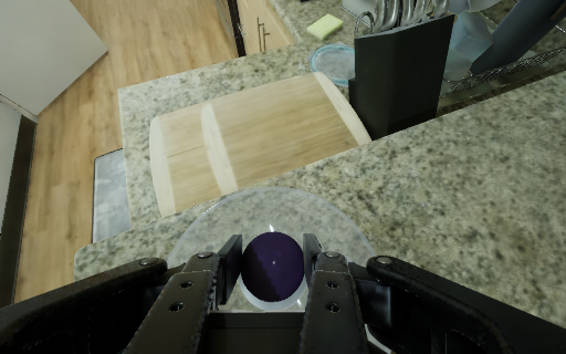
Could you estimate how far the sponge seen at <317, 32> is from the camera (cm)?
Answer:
Estimated at 63.8 cm.
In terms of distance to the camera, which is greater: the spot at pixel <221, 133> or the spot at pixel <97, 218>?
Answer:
The spot at pixel <97, 218> is further away.
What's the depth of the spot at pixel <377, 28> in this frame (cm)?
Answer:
About 38.4 cm from the camera.
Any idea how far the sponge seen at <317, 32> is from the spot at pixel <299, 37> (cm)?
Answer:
Somewhere around 6.0 cm.
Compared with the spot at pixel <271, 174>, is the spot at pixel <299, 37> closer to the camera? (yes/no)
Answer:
No
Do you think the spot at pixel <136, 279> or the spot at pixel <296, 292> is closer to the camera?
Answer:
Pretty sure it's the spot at pixel <136, 279>.
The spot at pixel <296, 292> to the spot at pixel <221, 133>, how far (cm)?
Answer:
It comes to 41.6 cm.
